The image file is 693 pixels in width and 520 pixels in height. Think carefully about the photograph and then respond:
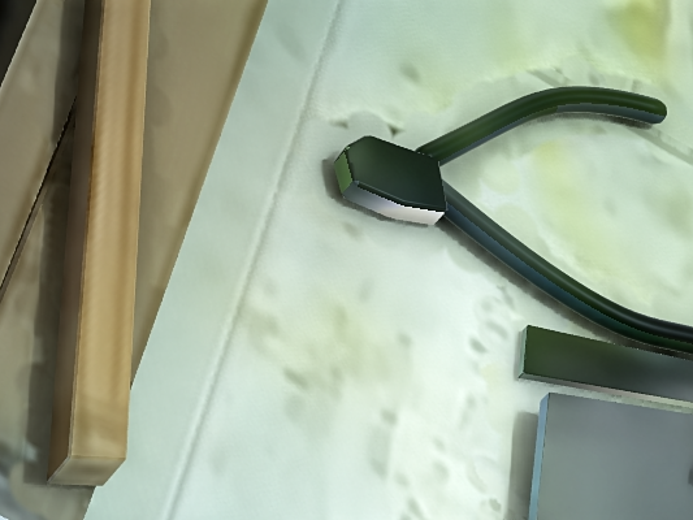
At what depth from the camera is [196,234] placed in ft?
2.673

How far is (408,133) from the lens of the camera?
871 mm

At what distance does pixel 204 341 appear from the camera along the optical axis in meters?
0.797

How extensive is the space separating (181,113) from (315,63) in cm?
16.0

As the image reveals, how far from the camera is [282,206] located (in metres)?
0.834

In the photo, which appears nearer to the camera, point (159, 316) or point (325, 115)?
point (159, 316)

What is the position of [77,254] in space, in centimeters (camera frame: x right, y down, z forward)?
(-5.5, -0.1, 66.6)

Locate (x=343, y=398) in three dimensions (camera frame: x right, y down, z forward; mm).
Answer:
(-1, 35, 809)

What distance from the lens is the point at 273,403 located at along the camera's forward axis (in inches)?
31.37

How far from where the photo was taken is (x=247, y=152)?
0.839 meters

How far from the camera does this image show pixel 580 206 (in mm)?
888

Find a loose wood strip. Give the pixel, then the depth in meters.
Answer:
[115, 129], 0.684 meters

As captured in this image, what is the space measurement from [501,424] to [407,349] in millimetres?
31

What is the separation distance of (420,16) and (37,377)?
10.79 inches

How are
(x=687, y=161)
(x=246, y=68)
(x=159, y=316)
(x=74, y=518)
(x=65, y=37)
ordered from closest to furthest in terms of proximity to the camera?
(x=74, y=518), (x=65, y=37), (x=159, y=316), (x=246, y=68), (x=687, y=161)

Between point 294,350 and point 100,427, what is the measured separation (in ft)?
0.571

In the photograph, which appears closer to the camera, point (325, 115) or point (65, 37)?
point (65, 37)

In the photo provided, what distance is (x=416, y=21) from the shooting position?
0.896m
